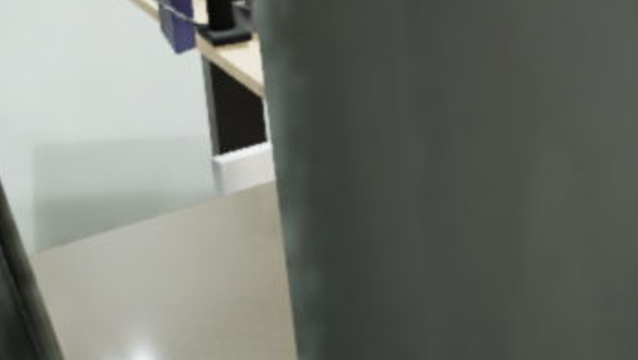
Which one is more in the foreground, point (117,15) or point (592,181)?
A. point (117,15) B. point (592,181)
B. point (592,181)
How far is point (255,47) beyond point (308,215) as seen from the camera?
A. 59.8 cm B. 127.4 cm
B. 127.4 cm
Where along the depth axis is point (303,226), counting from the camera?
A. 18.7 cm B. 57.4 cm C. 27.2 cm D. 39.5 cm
D. 39.5 cm
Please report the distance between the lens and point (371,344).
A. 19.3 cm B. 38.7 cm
B. 38.7 cm
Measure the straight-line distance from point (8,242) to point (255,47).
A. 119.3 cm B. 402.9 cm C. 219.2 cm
A. 119.3 cm
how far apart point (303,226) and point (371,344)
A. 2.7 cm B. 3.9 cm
B. 3.9 cm
